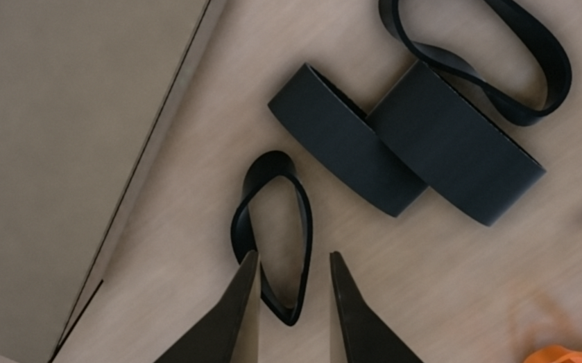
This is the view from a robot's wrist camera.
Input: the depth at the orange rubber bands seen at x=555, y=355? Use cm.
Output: 19.8 cm.
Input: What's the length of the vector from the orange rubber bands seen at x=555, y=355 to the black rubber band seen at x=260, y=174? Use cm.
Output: 10.3 cm.
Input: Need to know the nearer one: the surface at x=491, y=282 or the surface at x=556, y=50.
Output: The surface at x=556, y=50.
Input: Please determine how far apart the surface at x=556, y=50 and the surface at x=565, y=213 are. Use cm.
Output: 5.5 cm.
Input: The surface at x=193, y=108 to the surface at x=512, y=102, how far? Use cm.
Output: 9.0 cm.
